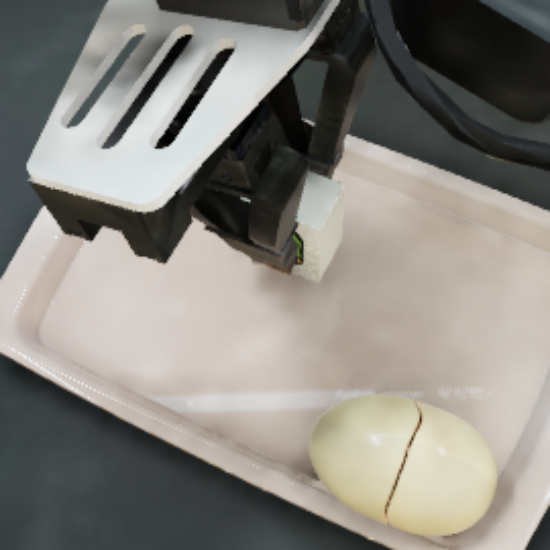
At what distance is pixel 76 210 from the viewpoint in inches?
9.62

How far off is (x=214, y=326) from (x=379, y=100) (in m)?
0.134

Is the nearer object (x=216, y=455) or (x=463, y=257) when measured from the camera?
(x=216, y=455)

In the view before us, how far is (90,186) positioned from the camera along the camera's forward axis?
9.12 inches

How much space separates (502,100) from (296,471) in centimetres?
17.6

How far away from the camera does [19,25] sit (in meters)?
0.464

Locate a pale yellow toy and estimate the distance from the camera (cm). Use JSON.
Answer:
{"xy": [434, 504], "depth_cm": 30.0}

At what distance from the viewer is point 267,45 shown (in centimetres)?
24.5

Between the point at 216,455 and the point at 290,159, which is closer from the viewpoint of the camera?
the point at 290,159

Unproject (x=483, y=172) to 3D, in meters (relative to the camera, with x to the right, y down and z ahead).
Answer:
(0.088, -0.044, 0.411)

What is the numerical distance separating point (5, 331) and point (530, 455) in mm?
199

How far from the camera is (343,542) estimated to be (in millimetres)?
333

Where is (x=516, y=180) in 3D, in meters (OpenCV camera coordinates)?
(0.101, -0.040, 0.408)

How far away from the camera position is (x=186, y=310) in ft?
1.242

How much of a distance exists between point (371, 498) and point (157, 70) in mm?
149

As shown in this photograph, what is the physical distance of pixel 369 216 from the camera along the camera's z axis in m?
0.398

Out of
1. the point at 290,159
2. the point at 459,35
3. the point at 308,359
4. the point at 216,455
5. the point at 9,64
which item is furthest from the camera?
the point at 9,64

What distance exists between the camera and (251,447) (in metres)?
0.349
